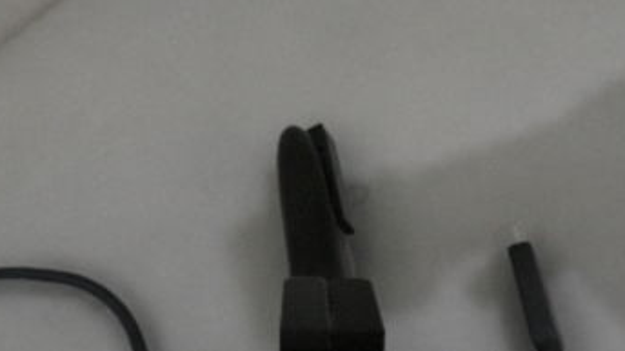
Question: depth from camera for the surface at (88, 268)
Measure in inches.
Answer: Around 9.7 in.

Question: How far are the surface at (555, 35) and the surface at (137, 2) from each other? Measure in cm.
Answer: Around 22.1 cm.

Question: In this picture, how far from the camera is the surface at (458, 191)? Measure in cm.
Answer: Around 22.4 cm.

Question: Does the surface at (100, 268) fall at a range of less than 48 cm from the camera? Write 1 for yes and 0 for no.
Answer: 1

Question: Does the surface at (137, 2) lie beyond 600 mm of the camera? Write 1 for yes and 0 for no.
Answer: 0

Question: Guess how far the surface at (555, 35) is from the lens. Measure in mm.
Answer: Around 260 mm.

